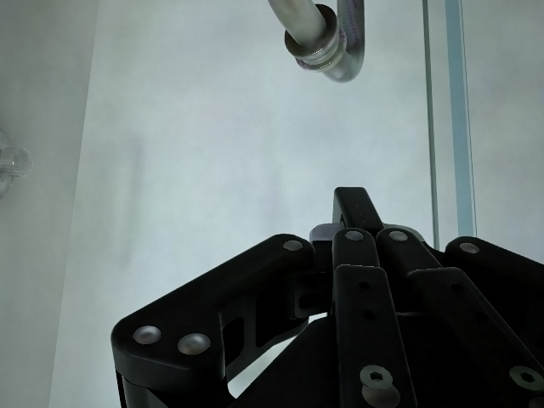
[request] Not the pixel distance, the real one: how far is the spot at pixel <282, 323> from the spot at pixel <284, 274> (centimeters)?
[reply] Roughly 2.0 centimeters.
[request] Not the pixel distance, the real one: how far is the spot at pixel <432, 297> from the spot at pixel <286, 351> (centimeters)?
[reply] Roughly 3.3 centimeters.
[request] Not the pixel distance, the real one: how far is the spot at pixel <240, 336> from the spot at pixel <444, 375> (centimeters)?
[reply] Roughly 4.8 centimeters.
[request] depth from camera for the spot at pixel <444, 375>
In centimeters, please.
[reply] 8.2 centimeters or so.
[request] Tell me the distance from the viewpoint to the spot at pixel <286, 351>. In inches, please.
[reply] It's 3.5 inches away.
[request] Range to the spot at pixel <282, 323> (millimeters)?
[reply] Looks like 126 millimeters.
